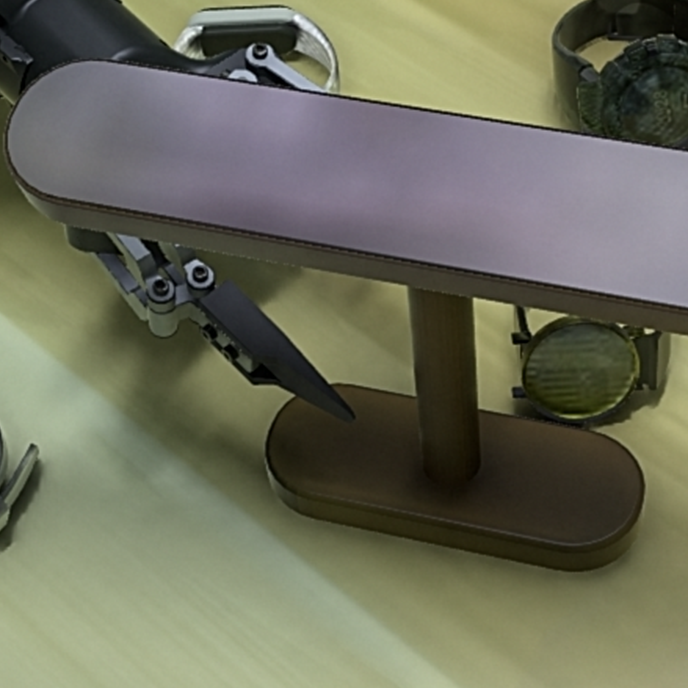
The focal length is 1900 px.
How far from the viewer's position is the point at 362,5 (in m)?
0.776

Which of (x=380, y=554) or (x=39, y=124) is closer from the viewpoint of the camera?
(x=39, y=124)

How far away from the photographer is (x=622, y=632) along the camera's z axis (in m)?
0.589

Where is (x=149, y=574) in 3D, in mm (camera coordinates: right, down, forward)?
(-63, 75, 616)

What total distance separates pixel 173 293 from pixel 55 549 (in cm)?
9.7

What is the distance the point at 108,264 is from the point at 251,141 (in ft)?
0.397

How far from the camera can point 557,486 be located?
0.606 meters

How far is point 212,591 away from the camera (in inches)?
24.02

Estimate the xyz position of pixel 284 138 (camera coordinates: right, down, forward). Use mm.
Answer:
(-16, -57, 524)

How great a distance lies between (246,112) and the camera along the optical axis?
1.735 feet

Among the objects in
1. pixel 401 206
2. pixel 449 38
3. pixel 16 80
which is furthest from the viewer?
pixel 449 38

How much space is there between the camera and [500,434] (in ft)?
2.036

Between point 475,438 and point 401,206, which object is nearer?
point 401,206

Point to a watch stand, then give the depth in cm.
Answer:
(358, 191), 51.3 cm

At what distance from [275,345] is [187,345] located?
3.44 inches

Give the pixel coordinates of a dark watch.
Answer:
(580, 358)

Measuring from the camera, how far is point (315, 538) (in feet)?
2.032

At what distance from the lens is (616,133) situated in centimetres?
69.1

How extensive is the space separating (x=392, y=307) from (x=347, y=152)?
16.4 cm
